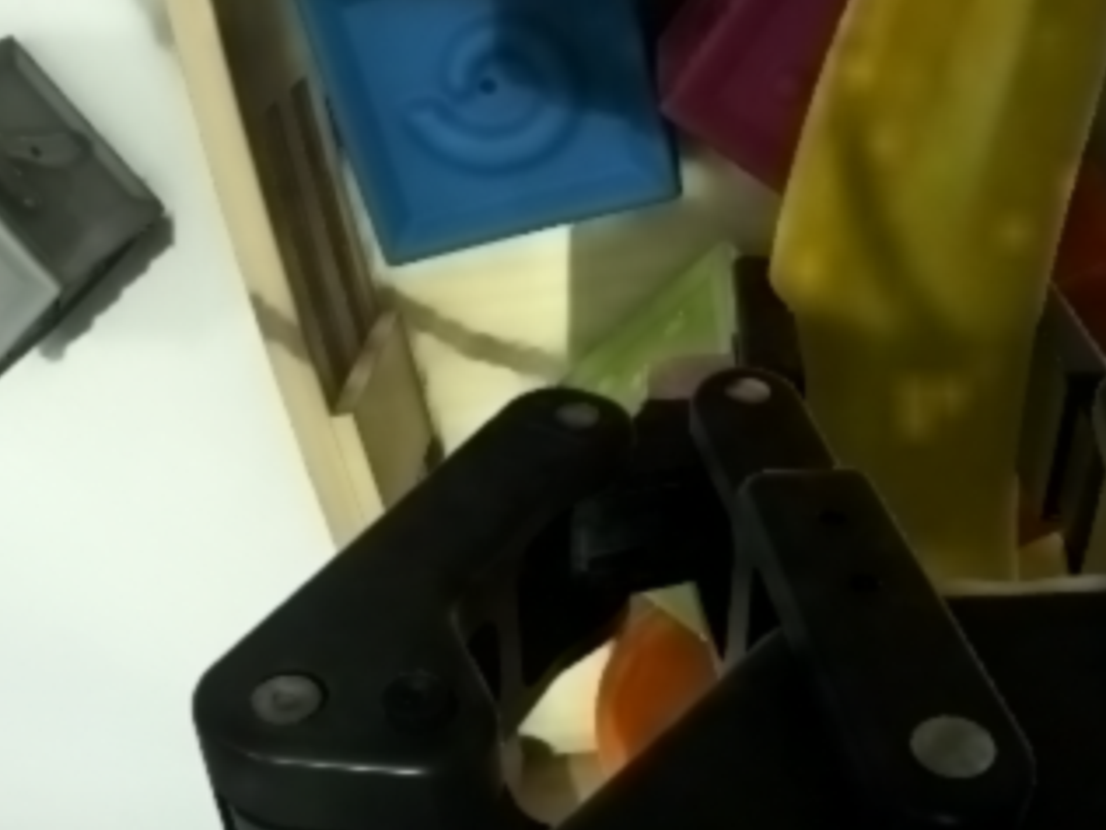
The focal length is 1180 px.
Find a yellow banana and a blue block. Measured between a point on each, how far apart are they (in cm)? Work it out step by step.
Yellow banana: pixel (939, 278), depth ≈ 13.7 cm
Blue block: pixel (551, 33), depth ≈ 19.3 cm
Difference in the image plane ≈ 6.5 cm
Depth difference = 19.3 - 13.7 = 5.6 cm
Straight-line distance = √(difference in the image plane² + depth difference²) = √(6.5² + 5.6²) = 8.6 cm
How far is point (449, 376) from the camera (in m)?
0.273
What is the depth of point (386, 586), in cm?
9.2
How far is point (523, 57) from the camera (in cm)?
19.5
